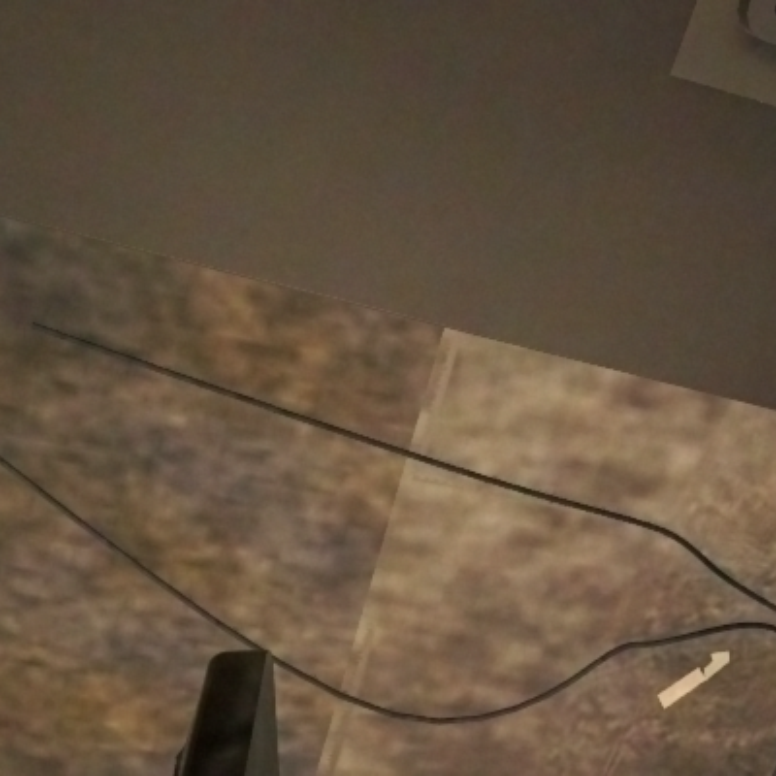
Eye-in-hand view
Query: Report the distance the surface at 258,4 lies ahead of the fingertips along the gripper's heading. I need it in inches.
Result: 14.2 in
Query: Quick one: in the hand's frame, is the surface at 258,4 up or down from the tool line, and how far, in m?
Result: Up: 0.084 m
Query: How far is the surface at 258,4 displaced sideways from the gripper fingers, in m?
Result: Left: 0.077 m
